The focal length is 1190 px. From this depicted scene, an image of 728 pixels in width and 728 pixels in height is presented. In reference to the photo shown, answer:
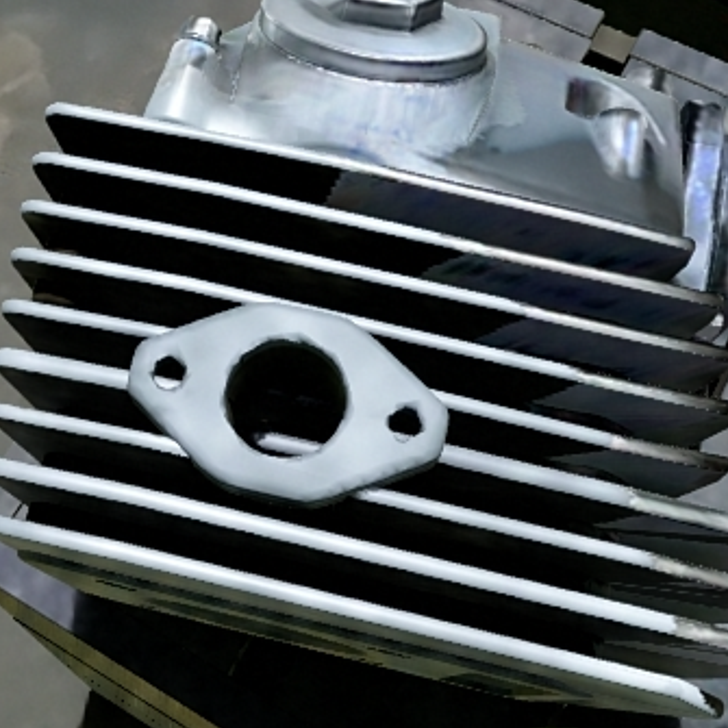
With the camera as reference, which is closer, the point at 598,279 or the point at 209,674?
the point at 598,279

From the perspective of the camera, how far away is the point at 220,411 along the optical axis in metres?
0.225

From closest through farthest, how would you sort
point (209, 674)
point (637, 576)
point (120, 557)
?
point (120, 557)
point (637, 576)
point (209, 674)

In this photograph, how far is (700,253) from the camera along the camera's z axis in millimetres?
272

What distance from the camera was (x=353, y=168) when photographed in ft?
0.799

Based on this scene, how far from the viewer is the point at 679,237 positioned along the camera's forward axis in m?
0.249

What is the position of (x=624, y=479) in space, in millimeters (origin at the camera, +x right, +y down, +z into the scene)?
(54, 24, 261)

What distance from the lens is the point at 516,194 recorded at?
0.250 metres

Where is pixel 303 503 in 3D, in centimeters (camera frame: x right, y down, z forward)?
(-1.2, 2.6, 22.3)

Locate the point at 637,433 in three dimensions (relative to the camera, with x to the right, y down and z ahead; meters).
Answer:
(0.058, 0.015, 0.266)

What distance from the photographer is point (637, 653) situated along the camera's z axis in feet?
0.871

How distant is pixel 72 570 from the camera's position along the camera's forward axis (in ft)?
0.801

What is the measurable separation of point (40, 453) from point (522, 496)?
104 mm

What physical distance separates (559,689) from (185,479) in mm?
85

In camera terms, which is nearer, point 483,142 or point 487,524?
point 487,524

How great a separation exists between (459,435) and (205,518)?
0.058m

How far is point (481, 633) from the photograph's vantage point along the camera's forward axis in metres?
0.223

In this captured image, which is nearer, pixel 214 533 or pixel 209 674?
pixel 214 533

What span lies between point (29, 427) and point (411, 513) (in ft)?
0.251

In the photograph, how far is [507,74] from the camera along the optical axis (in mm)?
275

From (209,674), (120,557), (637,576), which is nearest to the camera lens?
(120,557)

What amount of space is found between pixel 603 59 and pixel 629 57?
1.1cm

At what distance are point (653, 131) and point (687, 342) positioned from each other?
2.19 inches
